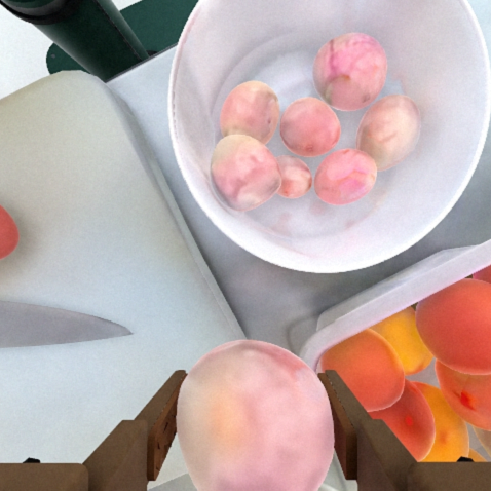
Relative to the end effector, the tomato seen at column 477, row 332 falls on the right.
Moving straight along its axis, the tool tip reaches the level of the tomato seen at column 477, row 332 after 4.0 cm.
